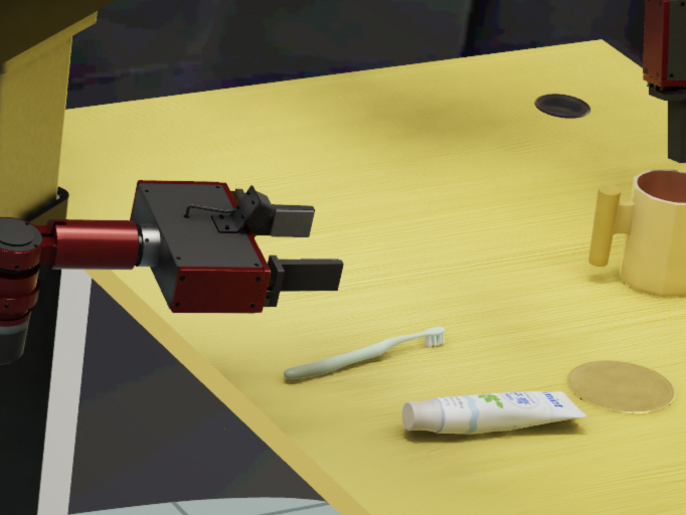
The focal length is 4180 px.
**Question:** Looking at this photo, what's the depth of the light green toothbrush near (322, 365)? Reply in plain English.
**Answer:** Around 379cm.

**Question:** In the actual world, the light green toothbrush near (322, 365) is how far from the beige cup near (676, 216)? Reply in plain English.
**Answer:** About 41cm apart.

**Question:** How distant is the white toothpaste tube near (508, 417) from the round brown coaster near (604, 377)? Reply in plain English.
**Answer:** Best guess: 16cm.

**Question:** Estimate depth: the round brown coaster near (604, 377). Reply in plain English.
**Answer:** 385cm, roughly.

**Question:** Does the white toothpaste tube near (508, 417) fall at a range of less than 200cm from the camera?
**Answer:** no

**Question:** Which is farther from the spot the photo was taken from, point (553, 513) or point (111, 118)? Reply in plain English.
**Answer:** Point (111, 118) is the more distant one.

**Question:** i need the depth for point (412, 309)
Reply in plain English.
**Answer:** Roughly 394cm.

**Question:** Give me the range from the camera to the beige cup near (676, 216). Reply in plain English.
**Answer:** 398cm.

